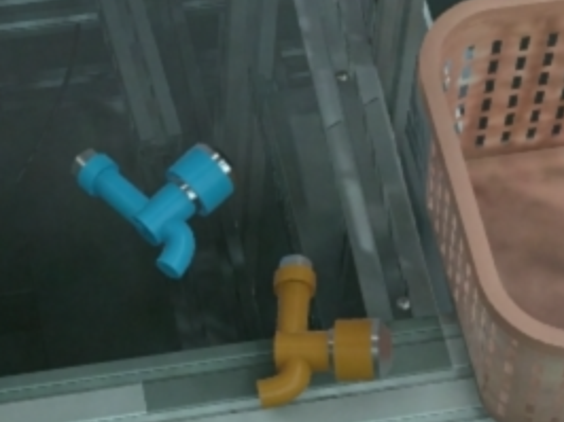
Relative to the camera, the blue faucet at (x=210, y=166) sits at a depth of 5 ft.
The estimated distance from pixel (x=187, y=412) to pixel (x=384, y=73) is 1 ft.
The range from the camera to the yellow-orange faucet at (x=327, y=350) is 5 ft.
Pixel (x=467, y=249) sits 5 ft from the camera.
In terms of distance to the camera, between pixel (x=454, y=141) and pixel (x=384, y=73) the larger belongs to pixel (x=384, y=73).
Pixel (x=469, y=96) has a depth from the camera of 5 ft.
